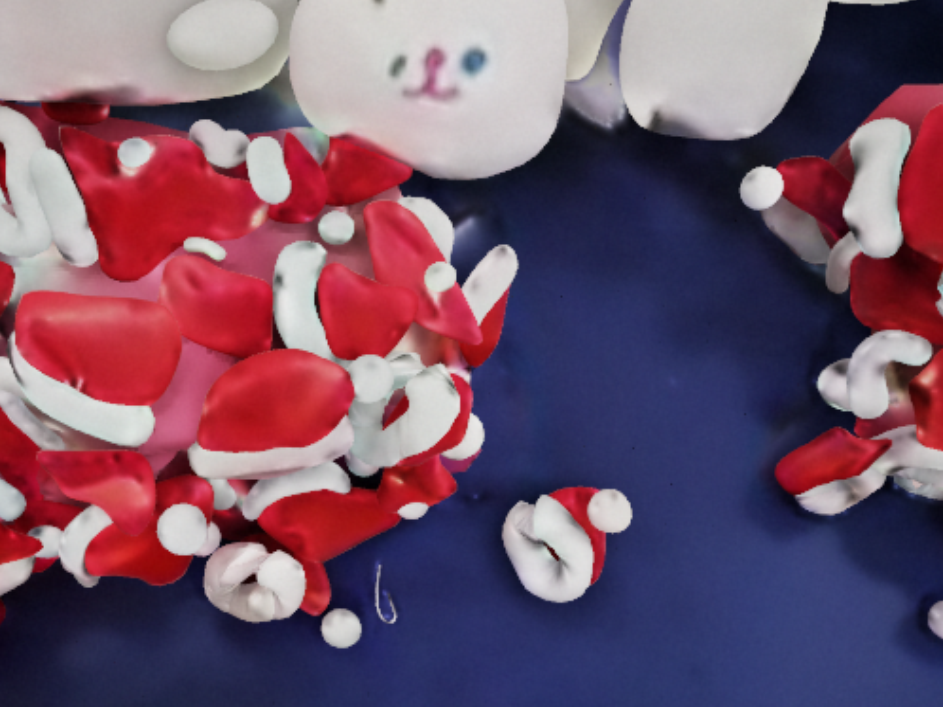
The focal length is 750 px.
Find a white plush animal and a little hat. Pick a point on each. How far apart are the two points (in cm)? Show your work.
White plush animal: pixel (504, 54), depth ≈ 26.4 cm
Little hat: pixel (290, 427), depth ≈ 24.5 cm
Difference across the image ≈ 15.0 cm
Depth difference = 26.4 − 24.5 = 1.9 cm
Total distance = √(difference across the image² + depth difference²) = √(15.0² + 1.9²) = 15.1 cm
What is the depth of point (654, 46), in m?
0.271
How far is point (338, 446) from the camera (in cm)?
26.1
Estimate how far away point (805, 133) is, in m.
0.320
